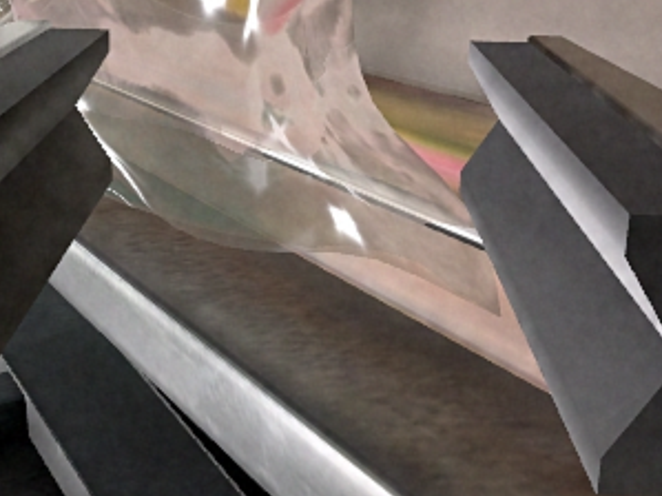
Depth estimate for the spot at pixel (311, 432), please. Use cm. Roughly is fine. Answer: 17
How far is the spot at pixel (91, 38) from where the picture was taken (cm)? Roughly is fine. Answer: 12
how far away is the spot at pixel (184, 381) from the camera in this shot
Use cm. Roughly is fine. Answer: 21
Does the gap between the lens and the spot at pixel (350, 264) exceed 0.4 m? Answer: no
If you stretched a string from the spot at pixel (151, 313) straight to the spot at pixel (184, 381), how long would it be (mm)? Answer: 18
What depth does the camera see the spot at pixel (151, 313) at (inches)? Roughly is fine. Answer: 9
